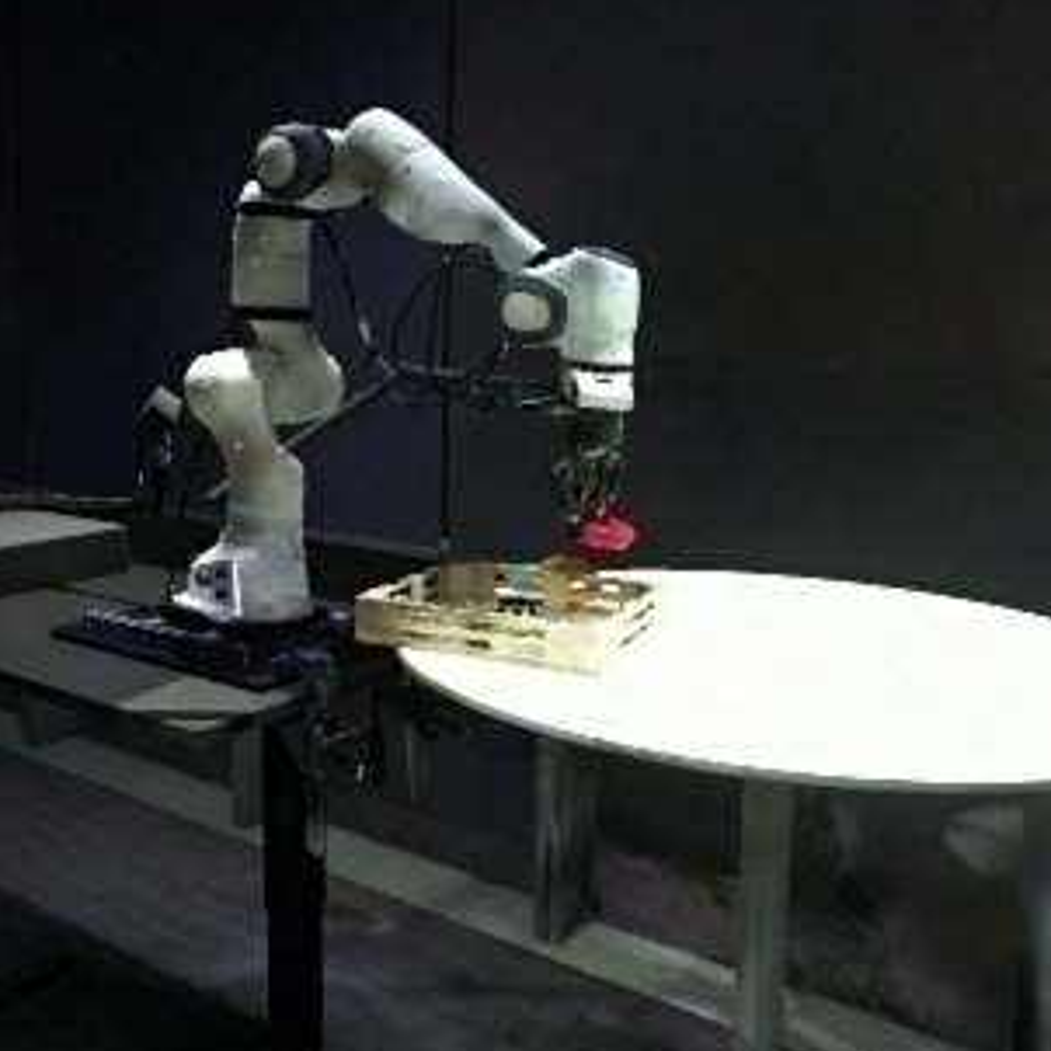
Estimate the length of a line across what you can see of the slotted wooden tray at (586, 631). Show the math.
Physical size ≈ 36.7 cm
Edge pixels: (355, 599), (656, 633)
Size in the image = √((656 - 355)² + (633 - 599)²) = 303 px
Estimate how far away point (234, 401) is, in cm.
167.8
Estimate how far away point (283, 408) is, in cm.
173.7
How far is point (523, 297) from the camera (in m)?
1.46
